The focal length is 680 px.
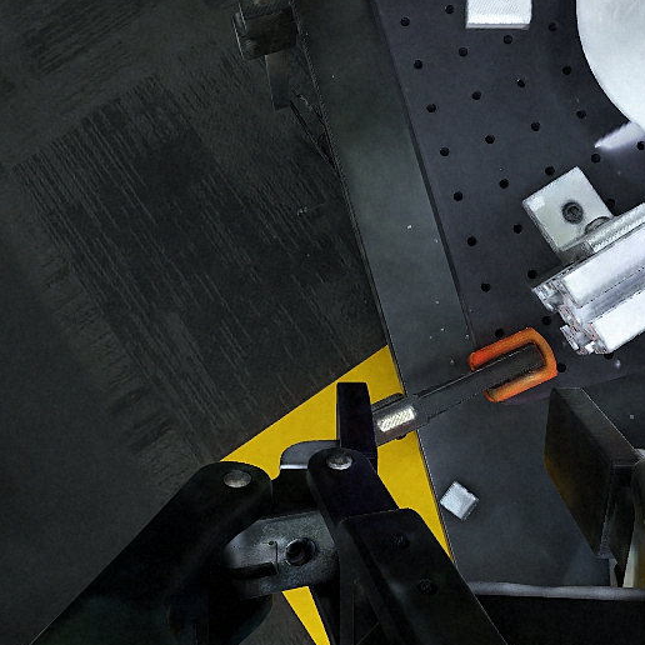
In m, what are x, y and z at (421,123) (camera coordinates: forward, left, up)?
(0.366, -0.054, 0.108)

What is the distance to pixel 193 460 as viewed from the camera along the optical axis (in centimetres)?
109.5

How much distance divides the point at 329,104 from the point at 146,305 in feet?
2.625

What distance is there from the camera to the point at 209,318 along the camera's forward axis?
1.115 metres

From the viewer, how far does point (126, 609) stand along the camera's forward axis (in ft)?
0.285

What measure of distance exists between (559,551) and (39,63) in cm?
115.5

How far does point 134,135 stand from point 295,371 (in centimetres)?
48.9

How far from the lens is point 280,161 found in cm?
113.6

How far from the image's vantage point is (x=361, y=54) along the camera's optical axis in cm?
38.2

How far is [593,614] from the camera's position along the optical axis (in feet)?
0.301

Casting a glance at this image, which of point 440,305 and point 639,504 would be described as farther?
point 440,305

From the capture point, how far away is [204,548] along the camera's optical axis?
100 mm

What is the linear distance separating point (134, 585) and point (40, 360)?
3.645 feet

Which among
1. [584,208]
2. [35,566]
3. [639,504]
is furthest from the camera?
[35,566]

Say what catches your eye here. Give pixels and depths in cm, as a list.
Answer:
- small silvery-white block [455,504]: 36.1 cm

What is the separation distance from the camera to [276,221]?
1128 millimetres

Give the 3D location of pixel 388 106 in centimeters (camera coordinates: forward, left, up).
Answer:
(38.0, -3.7, 12.2)

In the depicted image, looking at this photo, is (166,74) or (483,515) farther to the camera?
(166,74)
